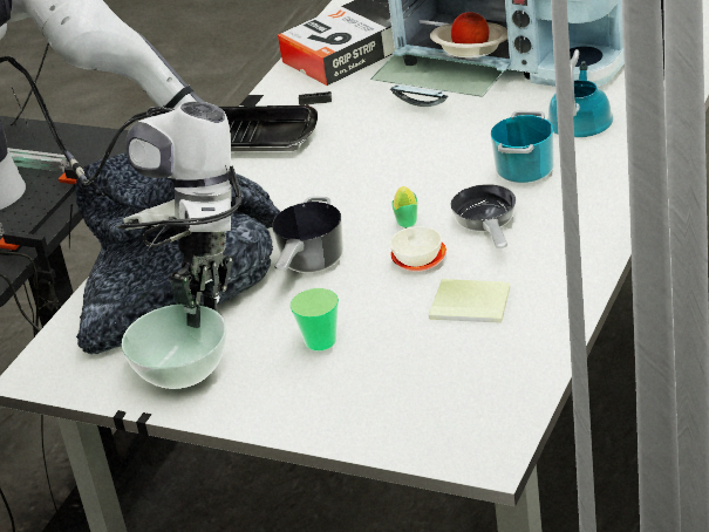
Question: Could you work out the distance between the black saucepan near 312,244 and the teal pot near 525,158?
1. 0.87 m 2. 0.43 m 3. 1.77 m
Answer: 2

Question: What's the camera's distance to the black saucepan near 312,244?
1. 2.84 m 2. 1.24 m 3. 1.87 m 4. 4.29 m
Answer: 1

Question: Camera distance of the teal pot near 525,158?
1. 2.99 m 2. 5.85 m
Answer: 1

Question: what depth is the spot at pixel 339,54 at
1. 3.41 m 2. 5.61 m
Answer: 1

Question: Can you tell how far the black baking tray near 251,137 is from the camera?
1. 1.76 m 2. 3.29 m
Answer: 2

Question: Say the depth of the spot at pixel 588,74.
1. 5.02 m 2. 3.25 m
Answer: 2

